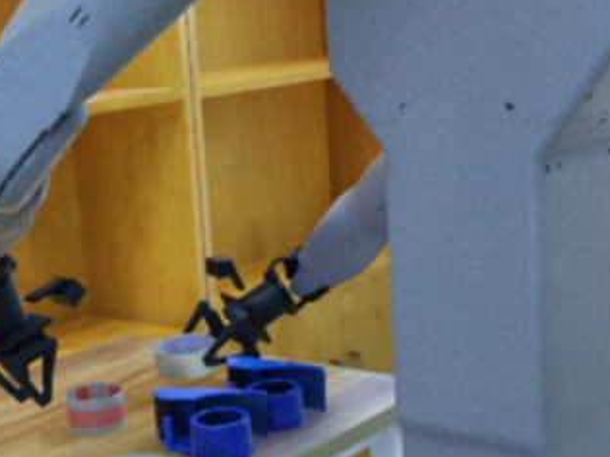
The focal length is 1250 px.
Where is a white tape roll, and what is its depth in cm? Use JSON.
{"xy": [179, 361], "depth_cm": 174.6}
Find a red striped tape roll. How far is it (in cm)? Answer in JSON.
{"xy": [103, 403], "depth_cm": 163.4}
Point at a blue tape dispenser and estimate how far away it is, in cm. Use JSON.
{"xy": [227, 428], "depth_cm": 149.1}
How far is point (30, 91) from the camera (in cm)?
88.4
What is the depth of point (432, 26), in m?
1.095
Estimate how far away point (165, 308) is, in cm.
232.9
